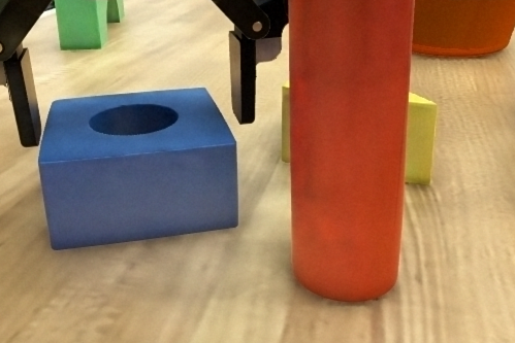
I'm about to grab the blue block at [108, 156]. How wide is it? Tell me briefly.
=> Close to 2.9in.
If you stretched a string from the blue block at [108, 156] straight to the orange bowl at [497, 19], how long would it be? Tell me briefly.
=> Somewhere around 14.0in.
